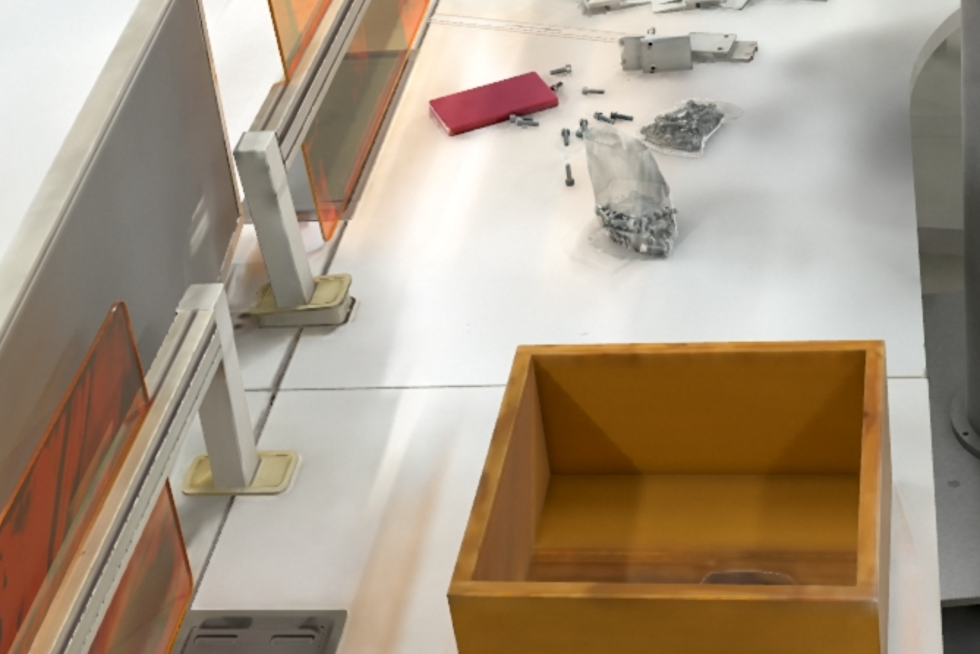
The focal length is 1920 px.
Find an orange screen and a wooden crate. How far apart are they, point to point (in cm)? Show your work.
Orange screen: at (65, 493), depth ≈ 133.3 cm
Wooden crate: at (806, 436), depth ≈ 157.4 cm
Difference in the image plane ≈ 54.8 cm
Depth difference = 157.4 − 133.3 = 24.1 cm
Distance = √(difference in the image plane² + depth difference²) = √(54.8² + 24.1²) = 59.9 cm
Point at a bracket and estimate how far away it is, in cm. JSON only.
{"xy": [718, 44], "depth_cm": 228.8}
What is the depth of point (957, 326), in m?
2.291
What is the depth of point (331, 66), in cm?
203.1
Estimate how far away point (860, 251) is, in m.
1.898
